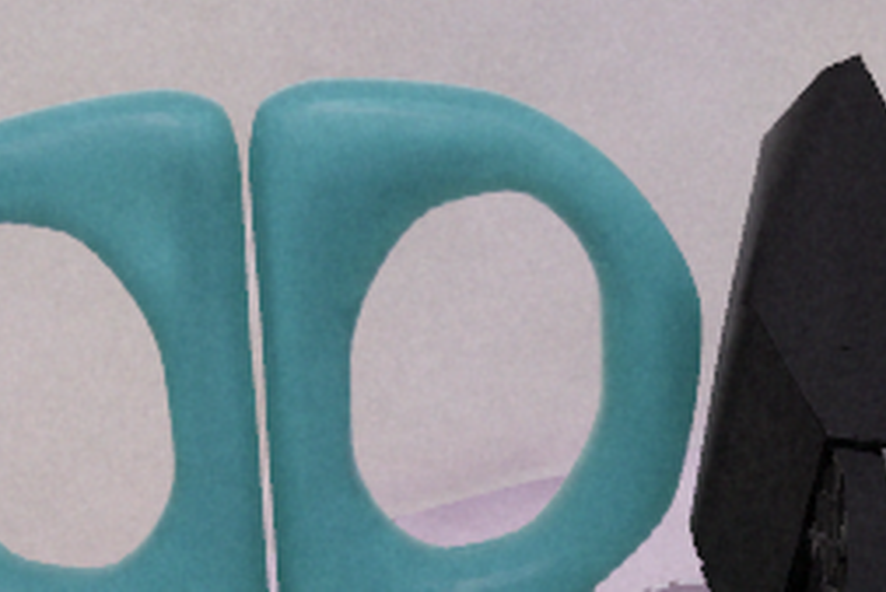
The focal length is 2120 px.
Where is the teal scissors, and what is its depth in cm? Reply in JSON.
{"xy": [323, 190], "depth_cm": 12.9}
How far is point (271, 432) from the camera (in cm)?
13.3
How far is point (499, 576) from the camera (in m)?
0.133
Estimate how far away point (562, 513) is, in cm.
13.3
